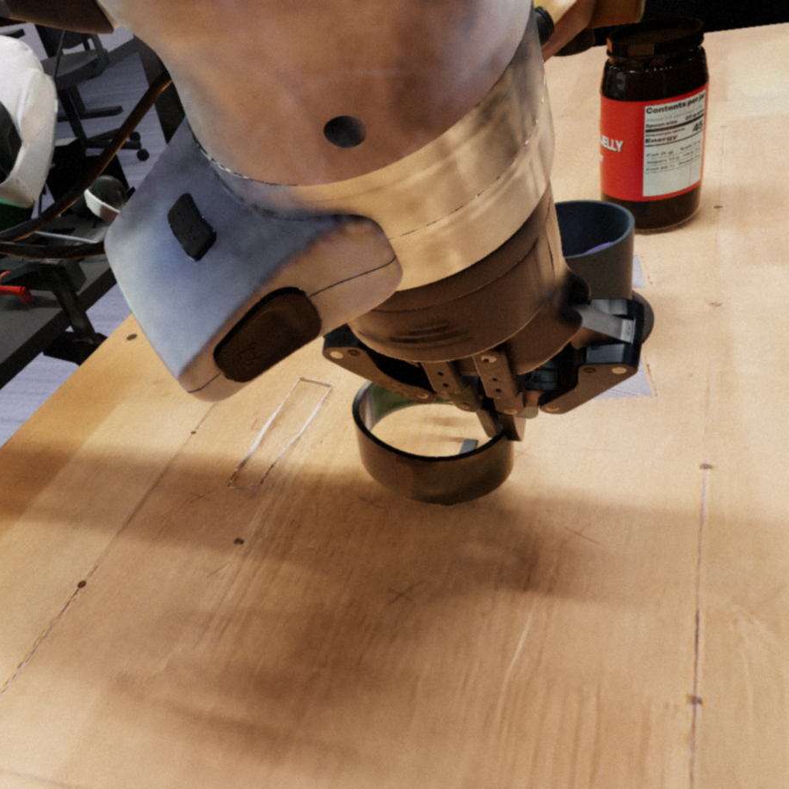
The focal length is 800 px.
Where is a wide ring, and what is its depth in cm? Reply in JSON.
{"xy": [489, 457], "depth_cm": 37.5}
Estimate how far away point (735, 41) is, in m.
0.875
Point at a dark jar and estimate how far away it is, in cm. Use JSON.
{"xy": [654, 184], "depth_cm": 56.5}
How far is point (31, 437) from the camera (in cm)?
55.7
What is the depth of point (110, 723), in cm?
35.7
